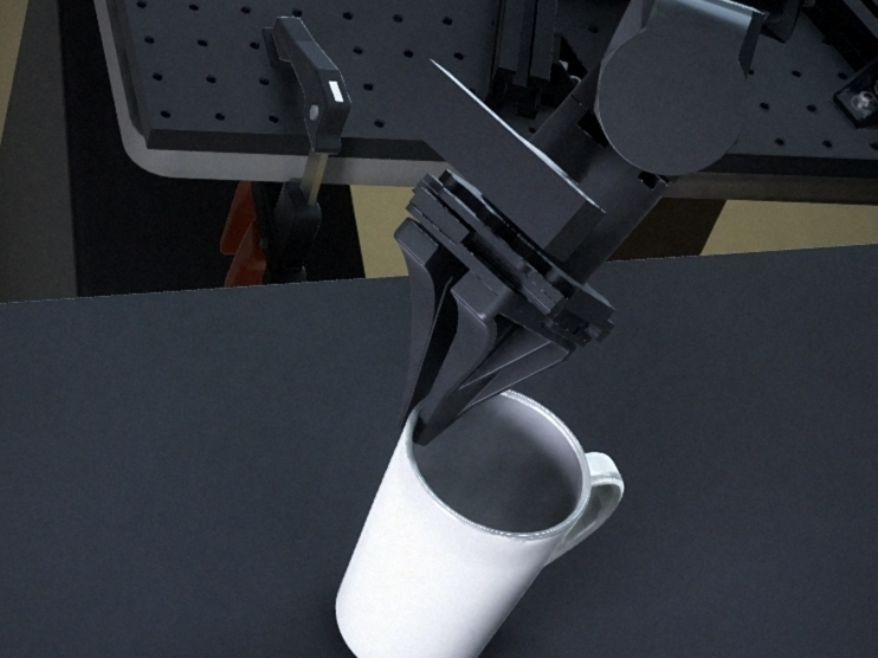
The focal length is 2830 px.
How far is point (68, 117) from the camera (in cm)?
204.9
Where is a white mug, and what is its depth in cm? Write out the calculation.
Position in the image: (477, 555)
Opposite edges: (345, 642), (554, 415)
Apparent size = sqrt((554 - 345)**2 + (642 - 415)**2) = 309 px
True size ~ 14.2 cm
Depth = focal length * true size / apparent size = 2830 * 14.2 / 309 = 130.1 cm
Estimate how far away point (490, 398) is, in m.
1.224
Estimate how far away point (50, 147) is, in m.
2.116
